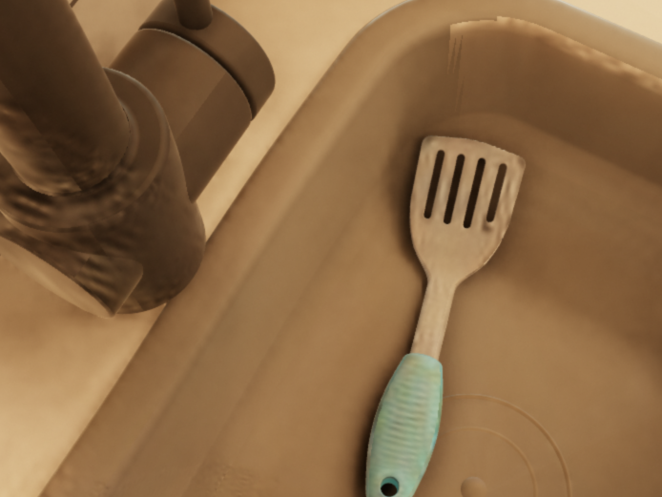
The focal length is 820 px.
Question: Order the tap near x=198, y=14 and the spatula near x=442, y=253 by distance to the camera: which is closest?
Answer: Between the spatula near x=442, y=253 and the tap near x=198, y=14, the nearer to the camera turns out to be the tap.

Question: How far is the point at x=604, y=299 from where the picture was taken?
Answer: The estimated depth of the point at x=604, y=299 from the camera is 27.7 centimetres.

Question: How far back from the lens is the point at x=446, y=42?
Answer: The estimated depth of the point at x=446, y=42 from the camera is 24.1 centimetres.

Question: In three-dimensional space, how far apart are the spatula near x=442, y=253 and the tap near x=198, y=14?
Answer: A straight line from the spatula near x=442, y=253 to the tap near x=198, y=14 would be 12.9 centimetres long.

Question: Find the distance between the point at x=570, y=72 and the camera.
Answer: In camera coordinates, the point at x=570, y=72 has a depth of 24.2 centimetres.

Question: nearer the camera? the point at x=409, y=475 or the point at x=204, y=227
Answer: Between the point at x=409, y=475 and the point at x=204, y=227, the one that comes first in depth is the point at x=204, y=227.

Question: how far is the point at x=204, y=227 from the point at x=556, y=413 in real life
Answer: Going straight from the point at x=556, y=413 to the point at x=204, y=227 covers 13.1 centimetres.

